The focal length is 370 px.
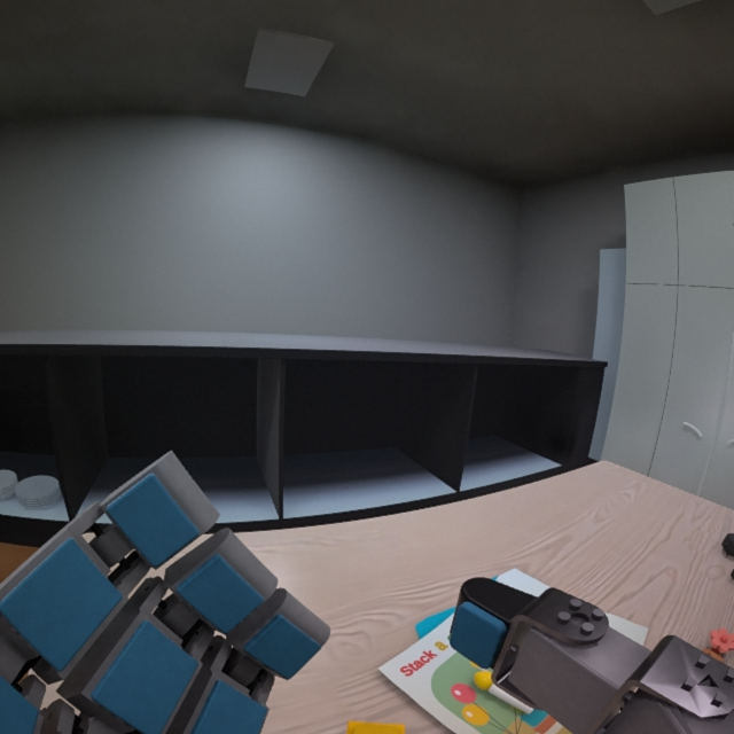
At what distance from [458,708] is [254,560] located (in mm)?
259

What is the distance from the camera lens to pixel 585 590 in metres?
0.341

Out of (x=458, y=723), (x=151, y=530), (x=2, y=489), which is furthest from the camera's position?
(x=2, y=489)

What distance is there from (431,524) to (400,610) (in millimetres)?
197

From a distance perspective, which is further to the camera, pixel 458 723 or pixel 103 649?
pixel 458 723

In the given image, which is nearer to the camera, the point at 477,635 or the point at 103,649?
the point at 103,649

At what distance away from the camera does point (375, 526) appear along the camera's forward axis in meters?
0.504

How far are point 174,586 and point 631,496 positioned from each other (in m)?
0.807

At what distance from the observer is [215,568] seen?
3.56 inches

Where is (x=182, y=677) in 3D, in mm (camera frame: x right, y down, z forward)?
(-53, 89, 69)

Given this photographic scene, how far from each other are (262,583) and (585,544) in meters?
0.540

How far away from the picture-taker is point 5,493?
1.021 m

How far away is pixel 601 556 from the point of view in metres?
0.405

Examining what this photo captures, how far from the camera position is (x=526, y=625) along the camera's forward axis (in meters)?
0.087

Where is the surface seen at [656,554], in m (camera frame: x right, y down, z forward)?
(0.441, 0.286, 0.383)

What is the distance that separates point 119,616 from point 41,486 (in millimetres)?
1849

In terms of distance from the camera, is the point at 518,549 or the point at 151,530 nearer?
the point at 151,530

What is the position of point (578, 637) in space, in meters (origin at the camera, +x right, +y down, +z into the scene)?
(0.056, 0.072, 0.067)

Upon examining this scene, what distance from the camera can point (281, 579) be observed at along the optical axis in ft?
1.204

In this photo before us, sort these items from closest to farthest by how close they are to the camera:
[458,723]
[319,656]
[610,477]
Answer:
[458,723] → [319,656] → [610,477]

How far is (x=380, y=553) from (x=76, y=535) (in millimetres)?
428

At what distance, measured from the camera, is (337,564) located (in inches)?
16.06

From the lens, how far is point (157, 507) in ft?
0.276
